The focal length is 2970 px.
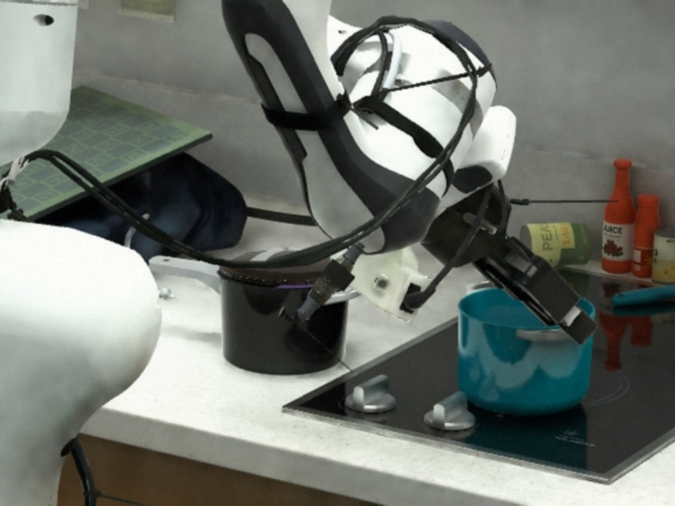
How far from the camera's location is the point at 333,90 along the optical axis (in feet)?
6.80

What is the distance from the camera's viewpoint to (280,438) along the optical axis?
7.828 ft

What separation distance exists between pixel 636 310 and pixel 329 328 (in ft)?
1.10

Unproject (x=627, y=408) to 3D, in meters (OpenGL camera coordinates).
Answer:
(0.240, -0.129, -2.458)

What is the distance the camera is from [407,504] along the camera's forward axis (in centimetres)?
231.8

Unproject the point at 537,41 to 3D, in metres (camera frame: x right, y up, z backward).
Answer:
(0.194, 0.206, -2.884)

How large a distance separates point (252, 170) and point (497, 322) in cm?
62.6

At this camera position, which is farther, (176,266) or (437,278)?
(176,266)

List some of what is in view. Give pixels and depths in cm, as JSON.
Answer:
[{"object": "small cylindrical container", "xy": [665, 274], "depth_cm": 280.4}, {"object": "stove knob", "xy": [454, 415], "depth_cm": 240.7}, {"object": "red bottle", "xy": [615, 245], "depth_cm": 283.3}]

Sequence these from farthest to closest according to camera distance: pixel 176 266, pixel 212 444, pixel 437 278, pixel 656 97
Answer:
pixel 656 97 > pixel 176 266 > pixel 212 444 > pixel 437 278

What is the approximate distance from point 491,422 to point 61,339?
679mm

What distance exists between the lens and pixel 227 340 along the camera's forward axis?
2.55 meters

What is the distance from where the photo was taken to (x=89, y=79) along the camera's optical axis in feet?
10.35

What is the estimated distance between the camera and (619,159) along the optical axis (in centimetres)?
282.7

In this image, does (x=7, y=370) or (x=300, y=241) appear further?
(x=300, y=241)

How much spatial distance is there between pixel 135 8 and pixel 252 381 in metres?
0.71

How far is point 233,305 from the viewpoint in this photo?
253.0 centimetres

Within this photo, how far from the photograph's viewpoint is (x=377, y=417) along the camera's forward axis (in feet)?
7.95
